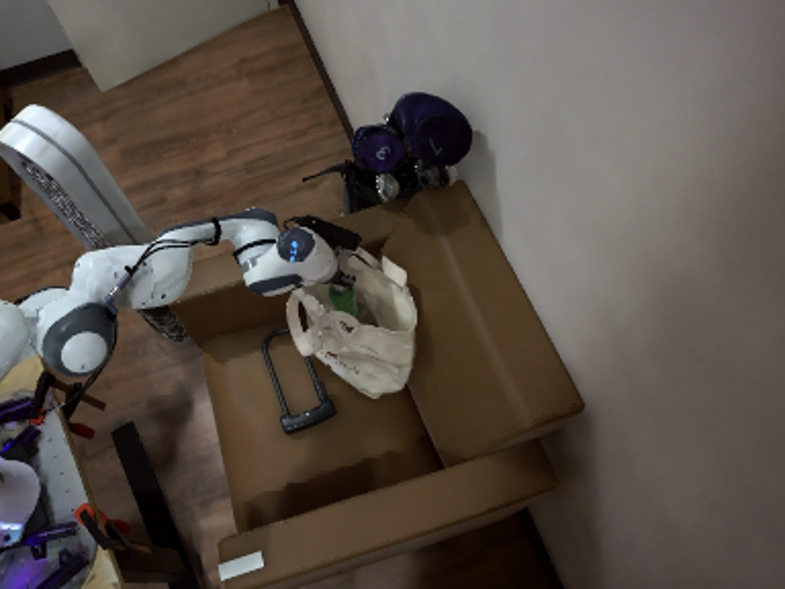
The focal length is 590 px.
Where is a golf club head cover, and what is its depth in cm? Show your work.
Location: (373, 146)
Opposite edges: (366, 125), (389, 171)
Size in the image = √((389 - 366)² + (171 - 125)²) = 51 px
True size ≈ 10.5 cm
Distance from the camera = focal length × true size / size in the image = 590 × 10.5 / 51 = 121.5 cm
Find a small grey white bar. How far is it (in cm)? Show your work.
Location: (229, 571)
Opposite edges: (219, 573), (263, 558)
Size in the image = √((263 - 219)² + (573 - 558)²) = 46 px
True size ≈ 9.1 cm
Distance from the camera = focal length × true size / size in the image = 590 × 9.1 / 46 = 116.7 cm
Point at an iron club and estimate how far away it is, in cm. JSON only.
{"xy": [424, 176], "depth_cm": 132.1}
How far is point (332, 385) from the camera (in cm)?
152.1
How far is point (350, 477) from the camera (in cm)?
142.7
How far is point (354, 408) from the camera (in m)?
1.49
